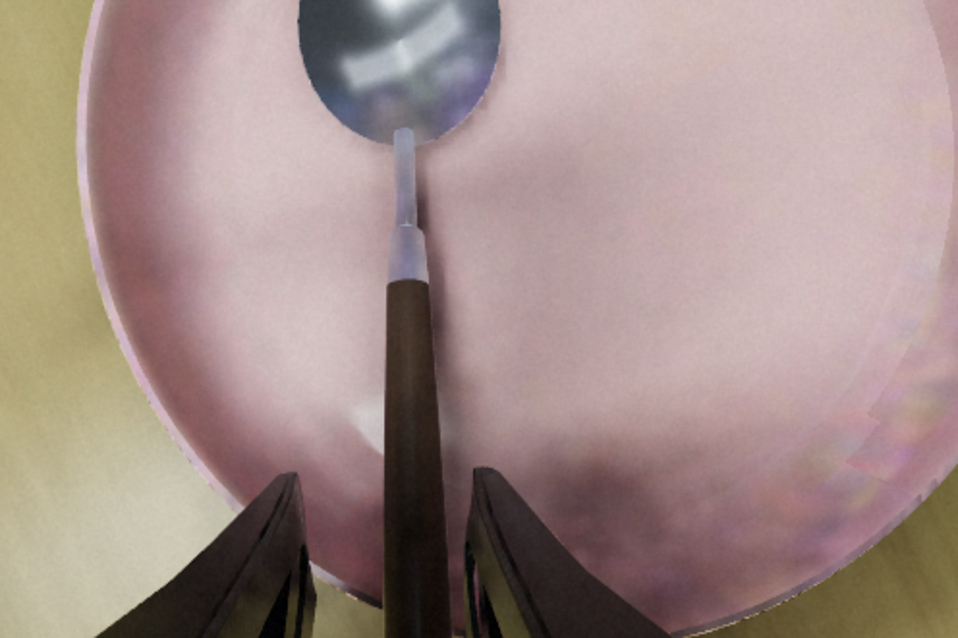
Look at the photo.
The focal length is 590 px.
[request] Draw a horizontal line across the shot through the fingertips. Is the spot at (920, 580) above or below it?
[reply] Below.
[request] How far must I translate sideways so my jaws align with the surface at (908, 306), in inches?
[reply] Right by 5.1 in.
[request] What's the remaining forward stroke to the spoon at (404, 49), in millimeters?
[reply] 92 mm.
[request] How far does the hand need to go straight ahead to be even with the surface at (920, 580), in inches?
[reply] 0.9 in.
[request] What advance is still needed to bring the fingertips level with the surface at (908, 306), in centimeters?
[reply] 5.3 cm.
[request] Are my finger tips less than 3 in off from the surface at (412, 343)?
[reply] Yes.
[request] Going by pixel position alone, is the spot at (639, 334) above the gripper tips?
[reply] Yes.
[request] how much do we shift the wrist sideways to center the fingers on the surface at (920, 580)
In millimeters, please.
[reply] Right by 140 mm.
